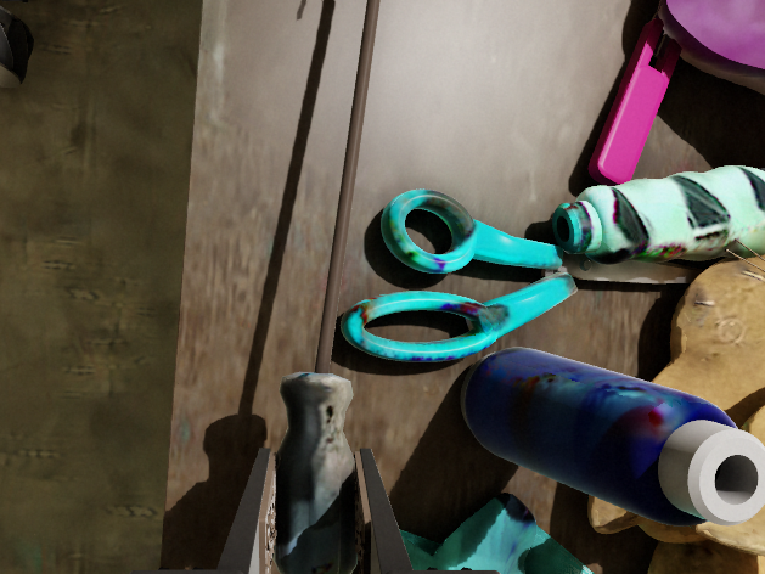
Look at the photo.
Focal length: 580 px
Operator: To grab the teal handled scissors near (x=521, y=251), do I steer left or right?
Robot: Right
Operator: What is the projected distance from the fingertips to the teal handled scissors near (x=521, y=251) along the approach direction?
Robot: Around 2.7 inches
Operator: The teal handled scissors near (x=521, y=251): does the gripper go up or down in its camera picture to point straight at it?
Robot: Up
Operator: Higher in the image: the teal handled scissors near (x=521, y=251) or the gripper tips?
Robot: The teal handled scissors near (x=521, y=251)
